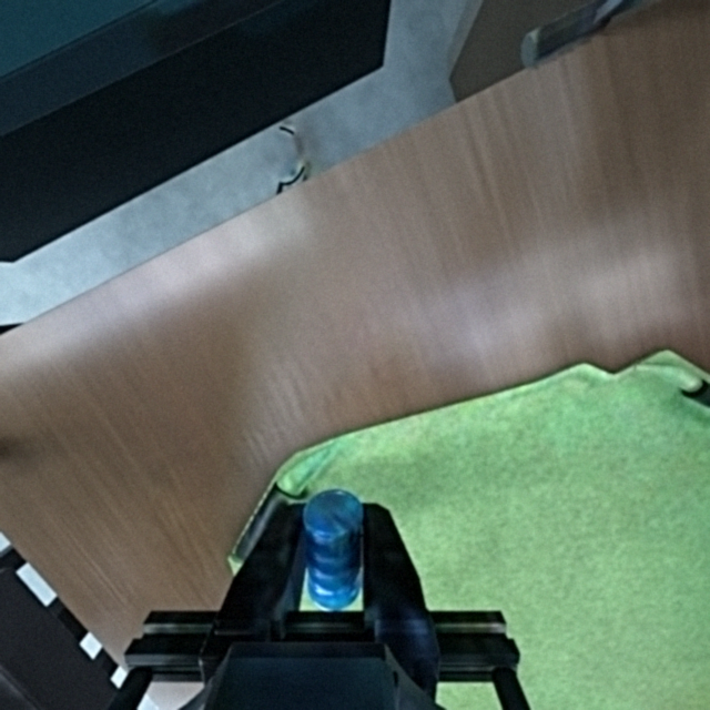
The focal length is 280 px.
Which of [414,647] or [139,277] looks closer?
[414,647]

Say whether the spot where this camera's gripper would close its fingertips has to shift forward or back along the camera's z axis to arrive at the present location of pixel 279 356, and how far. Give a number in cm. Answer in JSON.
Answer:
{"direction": "forward", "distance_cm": 1.9}

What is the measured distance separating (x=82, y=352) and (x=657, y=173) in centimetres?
27.1

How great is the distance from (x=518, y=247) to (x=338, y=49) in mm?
263

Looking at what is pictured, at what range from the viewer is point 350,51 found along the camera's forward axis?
25.4 centimetres

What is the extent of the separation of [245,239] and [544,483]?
191 mm

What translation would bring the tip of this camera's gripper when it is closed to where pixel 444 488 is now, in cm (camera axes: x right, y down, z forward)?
(5.6, 0.2, 3.2)

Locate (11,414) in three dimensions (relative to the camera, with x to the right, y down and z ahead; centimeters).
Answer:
(-17.6, 3.0, 14.6)

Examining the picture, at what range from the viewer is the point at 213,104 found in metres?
0.245

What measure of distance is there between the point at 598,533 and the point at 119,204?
506 mm

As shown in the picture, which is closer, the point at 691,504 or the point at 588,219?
the point at 588,219

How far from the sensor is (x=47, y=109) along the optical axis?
4.72 inches

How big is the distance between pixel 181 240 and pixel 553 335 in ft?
3.167

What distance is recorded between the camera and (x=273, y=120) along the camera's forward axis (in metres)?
0.296

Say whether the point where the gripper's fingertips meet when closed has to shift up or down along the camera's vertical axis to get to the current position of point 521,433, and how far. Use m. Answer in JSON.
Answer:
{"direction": "up", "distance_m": 0.029}

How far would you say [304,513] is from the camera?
105mm

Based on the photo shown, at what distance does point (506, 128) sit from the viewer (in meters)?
0.116

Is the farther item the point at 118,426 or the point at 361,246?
the point at 118,426

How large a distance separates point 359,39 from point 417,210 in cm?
24.5

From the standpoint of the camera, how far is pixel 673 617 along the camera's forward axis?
0.560ft

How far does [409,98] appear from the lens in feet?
2.429

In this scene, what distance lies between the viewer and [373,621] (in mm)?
71

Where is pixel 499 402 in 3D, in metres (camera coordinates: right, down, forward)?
(0.071, 0.023, 0.140)

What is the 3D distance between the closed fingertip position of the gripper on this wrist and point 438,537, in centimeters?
7.5

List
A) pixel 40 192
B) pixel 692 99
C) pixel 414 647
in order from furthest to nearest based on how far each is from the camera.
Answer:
pixel 40 192
pixel 692 99
pixel 414 647

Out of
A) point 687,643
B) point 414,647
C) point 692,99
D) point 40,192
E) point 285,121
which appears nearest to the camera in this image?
point 414,647

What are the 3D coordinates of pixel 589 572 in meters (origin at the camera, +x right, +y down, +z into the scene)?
(0.135, 0.126, 0.164)
